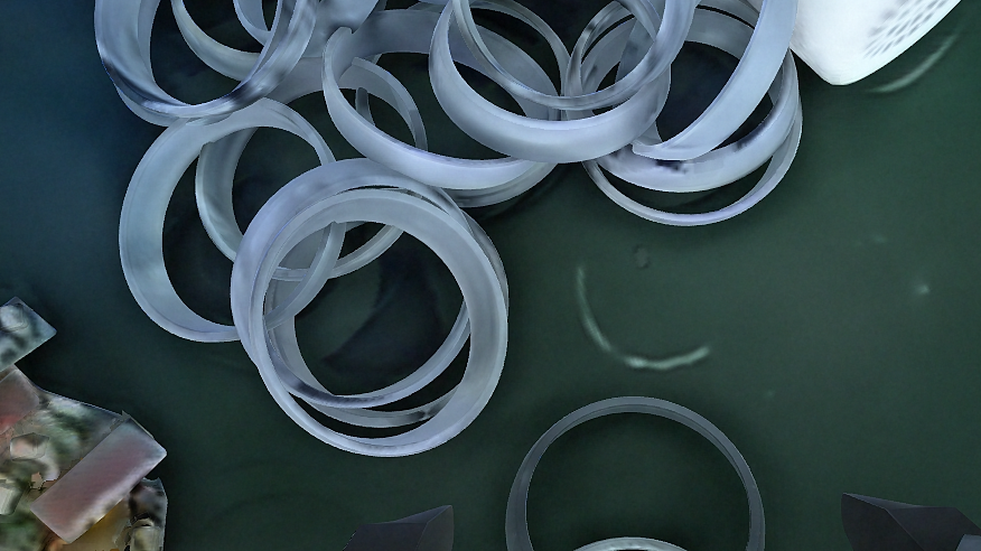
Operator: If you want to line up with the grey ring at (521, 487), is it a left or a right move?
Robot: left
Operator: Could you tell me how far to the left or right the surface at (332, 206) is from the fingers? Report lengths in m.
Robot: 0.071 m left
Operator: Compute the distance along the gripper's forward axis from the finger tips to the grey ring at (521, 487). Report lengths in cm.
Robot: 2.8 cm
